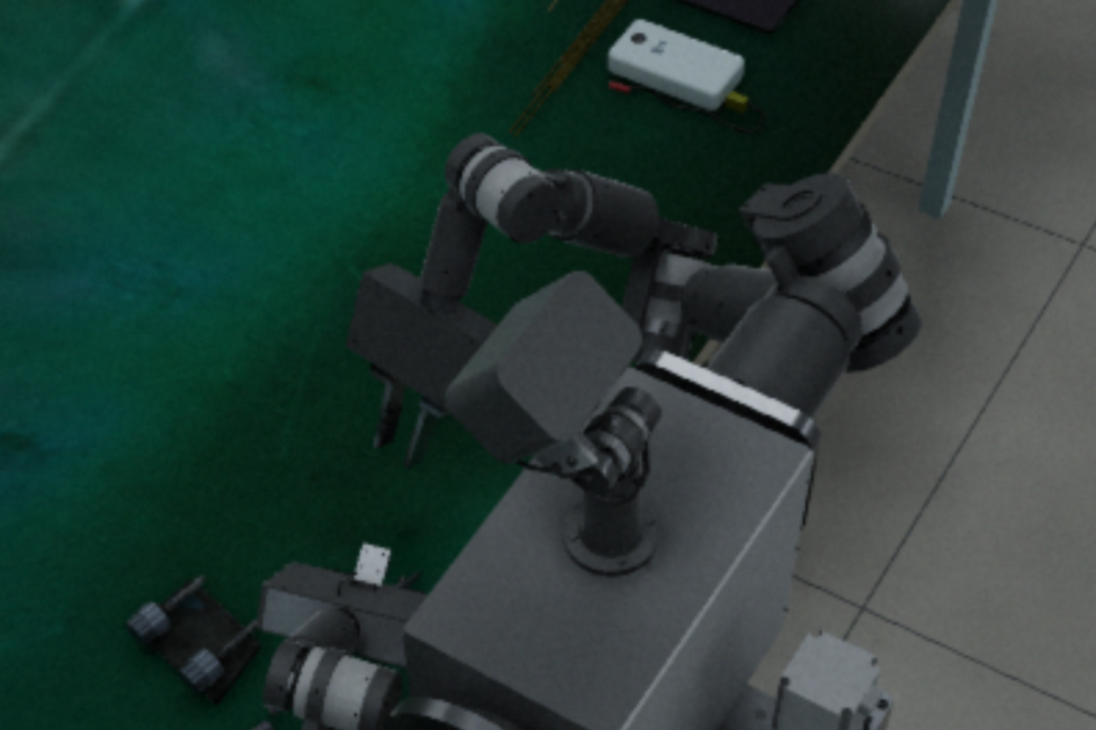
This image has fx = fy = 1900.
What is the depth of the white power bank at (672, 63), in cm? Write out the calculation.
True size ~ 15.5 cm
Edge pixels: (617, 42), (735, 87)
Size in the image = sqrt((735 - 617)**2 + (87 - 42)**2) = 126 px
Depth = focal length * true size / size in the image = 1900 * 15.5 / 126 = 233.7 cm
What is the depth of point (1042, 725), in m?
2.578
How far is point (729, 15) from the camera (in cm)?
232.1
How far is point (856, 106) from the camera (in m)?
2.229
